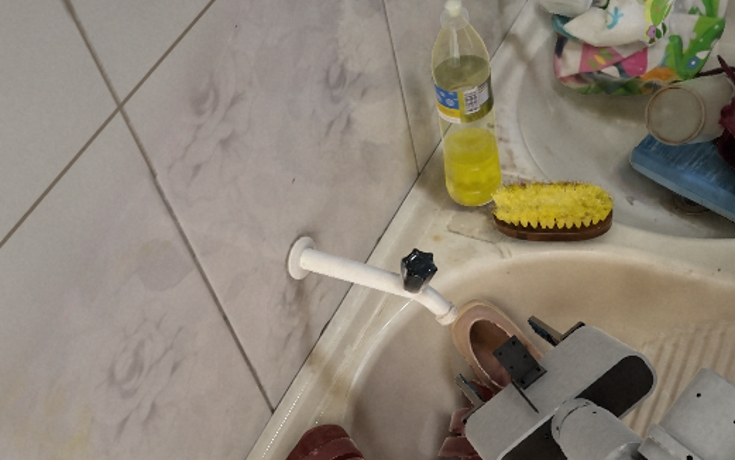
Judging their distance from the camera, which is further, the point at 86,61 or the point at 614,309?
the point at 614,309

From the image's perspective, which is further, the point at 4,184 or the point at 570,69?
the point at 570,69

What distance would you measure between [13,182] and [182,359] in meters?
0.243

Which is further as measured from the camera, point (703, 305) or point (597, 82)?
point (597, 82)

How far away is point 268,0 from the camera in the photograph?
2.417 ft

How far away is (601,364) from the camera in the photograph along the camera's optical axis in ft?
2.728

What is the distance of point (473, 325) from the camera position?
1.033m

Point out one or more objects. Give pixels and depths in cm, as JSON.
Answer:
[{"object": "yellow scrub brush", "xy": [594, 209], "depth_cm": 99.8}, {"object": "translucent plastic cup", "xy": [690, 99], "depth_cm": 114.1}, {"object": "yellow dish soap bottle", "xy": [456, 110], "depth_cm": 96.8}, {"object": "white tap", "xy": [298, 257], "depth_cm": 86.6}]

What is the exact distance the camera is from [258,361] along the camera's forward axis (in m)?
0.863

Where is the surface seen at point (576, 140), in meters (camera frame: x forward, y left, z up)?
(1.283, -0.274, 0.118)

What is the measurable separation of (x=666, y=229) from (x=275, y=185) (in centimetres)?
60.9

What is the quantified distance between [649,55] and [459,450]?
565 millimetres

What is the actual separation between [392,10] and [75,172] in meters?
0.418

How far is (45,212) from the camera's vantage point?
0.585m

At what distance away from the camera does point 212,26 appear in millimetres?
684

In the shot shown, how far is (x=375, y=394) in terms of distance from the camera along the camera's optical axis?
0.987 m

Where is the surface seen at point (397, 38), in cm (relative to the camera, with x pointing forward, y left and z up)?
(94.4, -2.9, 18.5)

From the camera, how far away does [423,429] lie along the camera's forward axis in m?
1.036
